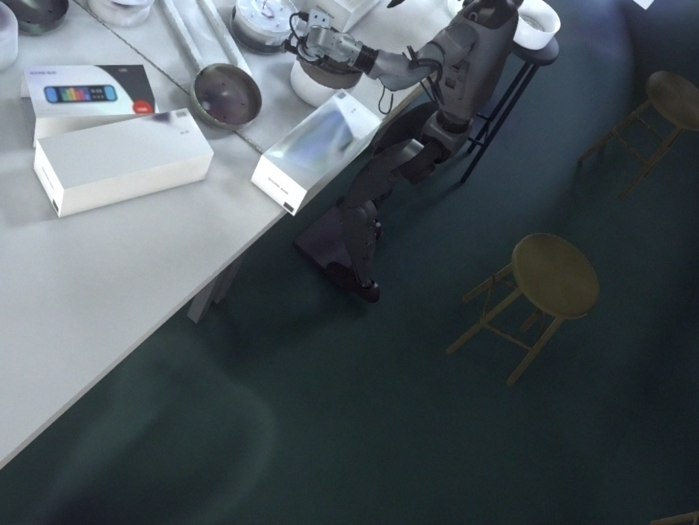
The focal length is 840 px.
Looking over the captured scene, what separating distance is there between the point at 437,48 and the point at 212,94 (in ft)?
1.830

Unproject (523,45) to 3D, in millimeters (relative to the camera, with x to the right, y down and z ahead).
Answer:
(580, -721, 2799)

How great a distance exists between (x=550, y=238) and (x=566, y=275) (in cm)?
13.5

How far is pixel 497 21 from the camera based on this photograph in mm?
2021

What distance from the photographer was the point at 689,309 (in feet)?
11.185

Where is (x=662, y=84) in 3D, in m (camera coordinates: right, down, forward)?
(1.254, -0.712, 3.372)

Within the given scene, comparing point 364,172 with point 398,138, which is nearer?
point 364,172

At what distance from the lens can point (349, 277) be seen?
9.127 ft

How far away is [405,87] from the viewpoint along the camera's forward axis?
1915mm

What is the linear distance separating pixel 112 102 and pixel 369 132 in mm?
618

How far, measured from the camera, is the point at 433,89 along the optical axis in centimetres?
199.7

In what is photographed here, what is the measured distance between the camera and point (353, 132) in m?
2.064

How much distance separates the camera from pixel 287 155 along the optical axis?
6.380ft

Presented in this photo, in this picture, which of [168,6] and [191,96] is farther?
[168,6]

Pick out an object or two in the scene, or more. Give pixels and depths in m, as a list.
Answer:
- dark round bowl (216, 96): 2.067 m
- white carton (338, 122): 2.065 m
- stool (543, 56): 2.825 m

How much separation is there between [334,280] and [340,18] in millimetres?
874

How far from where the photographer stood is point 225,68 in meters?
2.093

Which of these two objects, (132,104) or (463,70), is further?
(463,70)
